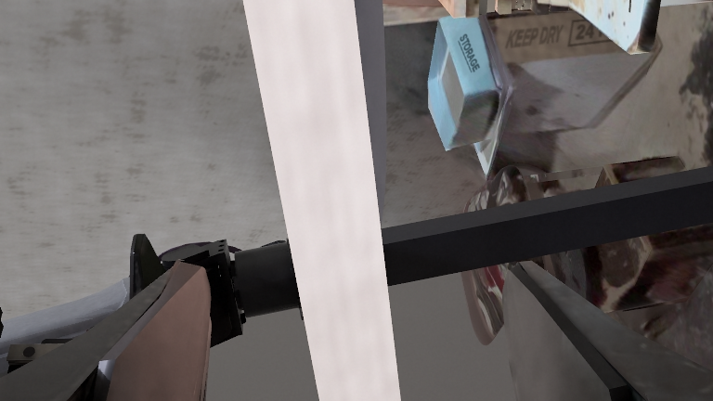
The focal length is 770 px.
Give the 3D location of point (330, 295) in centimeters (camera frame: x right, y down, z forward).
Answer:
(-0.4, 1.6, 12.8)

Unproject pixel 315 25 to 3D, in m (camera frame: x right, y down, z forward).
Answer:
(-0.006, -0.024, 0.105)

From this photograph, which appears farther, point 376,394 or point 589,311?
point 376,394

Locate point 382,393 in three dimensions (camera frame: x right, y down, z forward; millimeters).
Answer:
(5, 35, 140)

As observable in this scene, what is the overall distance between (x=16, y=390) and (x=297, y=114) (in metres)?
0.05

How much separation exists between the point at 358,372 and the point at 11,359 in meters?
0.30

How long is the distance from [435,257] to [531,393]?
0.59 metres

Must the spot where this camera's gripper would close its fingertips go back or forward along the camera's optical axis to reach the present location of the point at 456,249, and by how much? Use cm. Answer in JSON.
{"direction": "forward", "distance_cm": 57.1}

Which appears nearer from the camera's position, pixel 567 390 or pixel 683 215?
pixel 567 390

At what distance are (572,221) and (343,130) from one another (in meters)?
0.64

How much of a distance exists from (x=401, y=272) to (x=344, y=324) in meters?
0.59

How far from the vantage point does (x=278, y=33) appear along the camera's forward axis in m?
0.10

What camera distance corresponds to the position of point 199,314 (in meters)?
0.14

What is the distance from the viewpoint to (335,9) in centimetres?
10.5

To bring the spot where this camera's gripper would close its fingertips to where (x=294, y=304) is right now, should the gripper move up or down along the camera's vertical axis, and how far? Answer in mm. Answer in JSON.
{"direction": "down", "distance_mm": 85}

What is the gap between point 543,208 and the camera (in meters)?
0.73

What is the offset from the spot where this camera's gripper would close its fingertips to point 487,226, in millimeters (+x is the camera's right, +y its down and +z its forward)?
(122, 14, 569)

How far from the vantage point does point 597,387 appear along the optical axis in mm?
94

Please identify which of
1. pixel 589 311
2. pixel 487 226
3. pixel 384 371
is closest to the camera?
pixel 589 311

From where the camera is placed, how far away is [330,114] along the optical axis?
0.367 feet

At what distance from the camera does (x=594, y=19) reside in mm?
862

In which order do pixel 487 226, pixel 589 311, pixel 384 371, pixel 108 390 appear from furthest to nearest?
pixel 487 226 → pixel 384 371 → pixel 589 311 → pixel 108 390

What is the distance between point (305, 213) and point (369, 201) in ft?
0.03

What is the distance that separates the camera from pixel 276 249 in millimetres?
707

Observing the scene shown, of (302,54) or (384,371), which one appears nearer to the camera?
(302,54)

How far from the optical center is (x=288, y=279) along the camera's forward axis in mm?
692

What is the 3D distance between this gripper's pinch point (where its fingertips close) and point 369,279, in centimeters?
1.7
